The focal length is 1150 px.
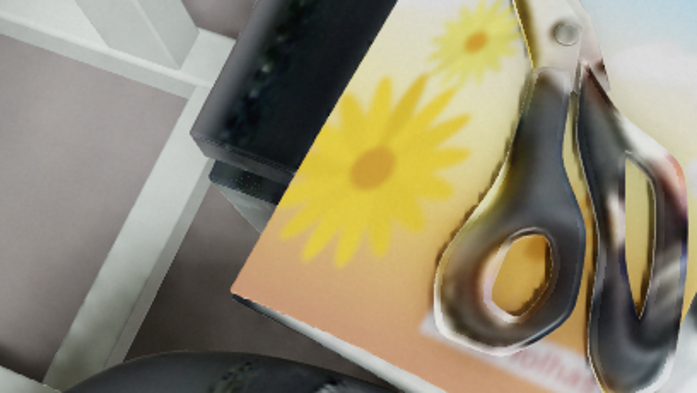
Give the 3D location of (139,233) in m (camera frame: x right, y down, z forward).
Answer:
(-0.171, 0.030, 0.954)

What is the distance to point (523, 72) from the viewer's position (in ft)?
1.256

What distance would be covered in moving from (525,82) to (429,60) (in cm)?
3.4

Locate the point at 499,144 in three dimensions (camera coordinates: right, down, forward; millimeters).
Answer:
(50, -17, 374)

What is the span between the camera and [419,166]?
376mm

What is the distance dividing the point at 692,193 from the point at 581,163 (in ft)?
0.119

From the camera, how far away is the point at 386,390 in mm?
437

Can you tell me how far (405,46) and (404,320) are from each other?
9.7 centimetres

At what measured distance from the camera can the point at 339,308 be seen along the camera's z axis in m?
0.363

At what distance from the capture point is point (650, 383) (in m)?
0.330

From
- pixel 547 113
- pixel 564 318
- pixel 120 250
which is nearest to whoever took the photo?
pixel 564 318

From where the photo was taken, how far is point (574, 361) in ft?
1.133

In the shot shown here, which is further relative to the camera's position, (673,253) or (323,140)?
(323,140)

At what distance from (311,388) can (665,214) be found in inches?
6.08

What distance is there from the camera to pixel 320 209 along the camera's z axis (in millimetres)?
376

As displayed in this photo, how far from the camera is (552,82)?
369mm

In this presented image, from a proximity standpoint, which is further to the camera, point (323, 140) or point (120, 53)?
point (120, 53)
